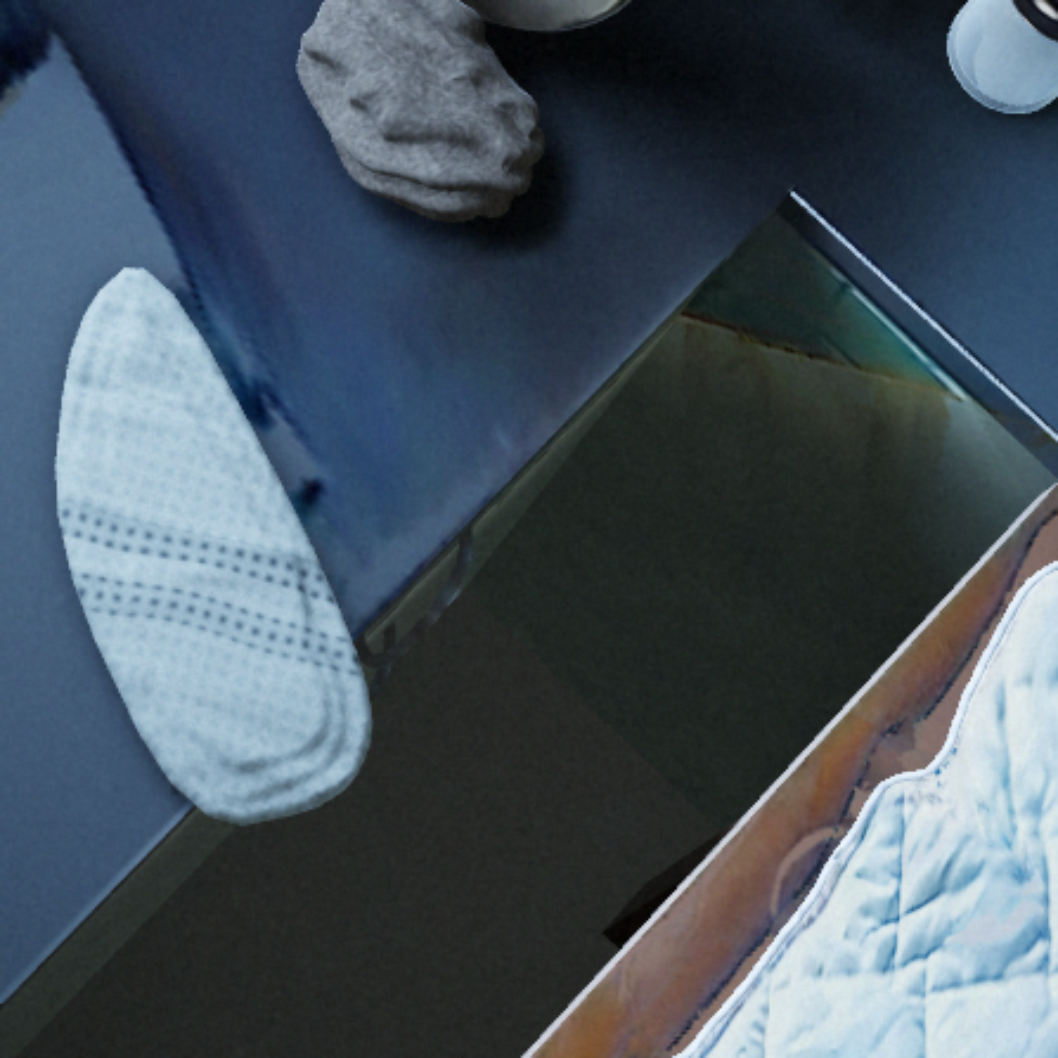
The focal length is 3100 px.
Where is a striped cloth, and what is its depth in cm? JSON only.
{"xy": [200, 524], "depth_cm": 141.9}
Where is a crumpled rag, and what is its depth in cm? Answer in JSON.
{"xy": [429, 152], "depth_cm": 146.9}
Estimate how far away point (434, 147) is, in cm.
147.1
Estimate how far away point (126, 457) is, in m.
1.420
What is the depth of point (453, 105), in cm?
147.4
